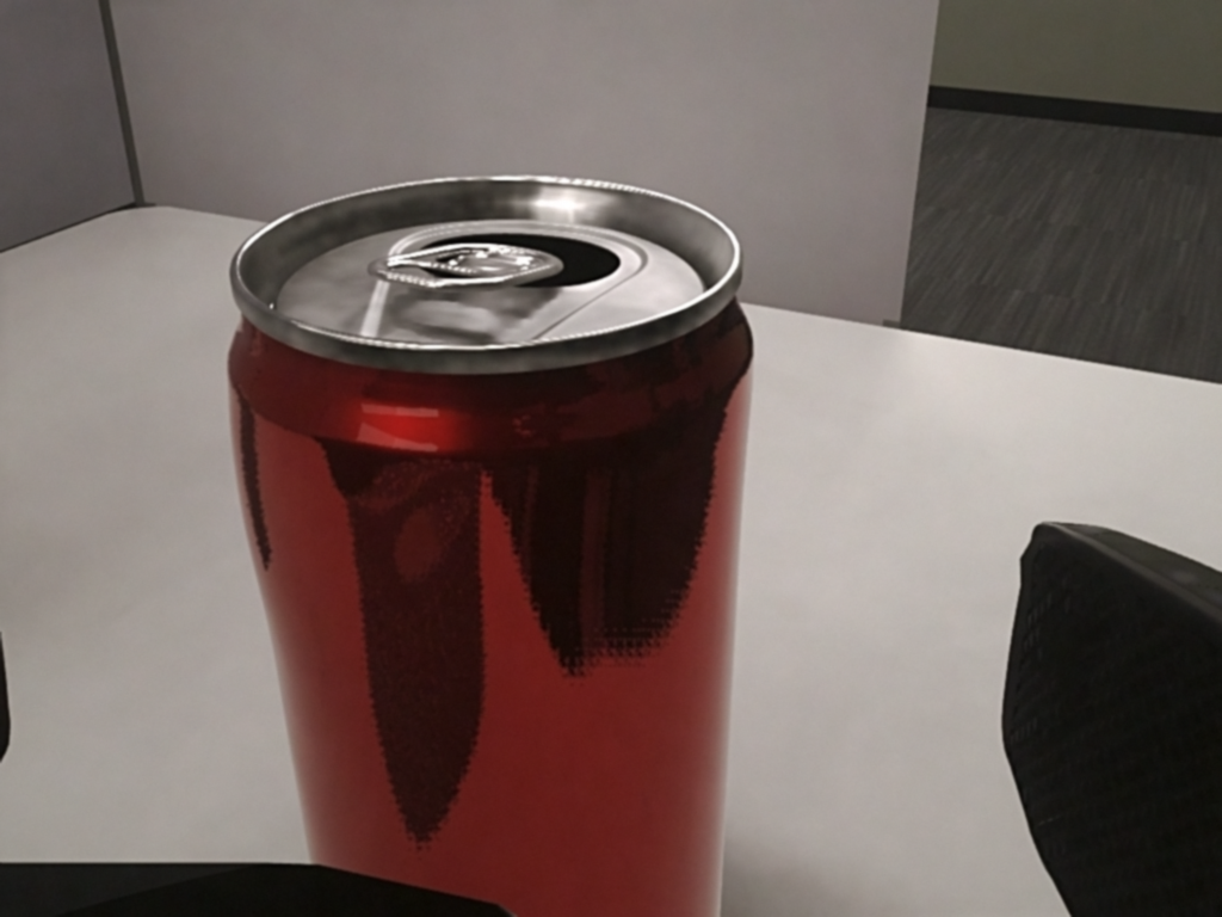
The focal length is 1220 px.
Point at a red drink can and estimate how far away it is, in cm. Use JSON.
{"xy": [535, 413], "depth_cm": 11.1}
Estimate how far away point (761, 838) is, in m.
0.253
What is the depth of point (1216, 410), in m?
0.426
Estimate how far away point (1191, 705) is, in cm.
7.9
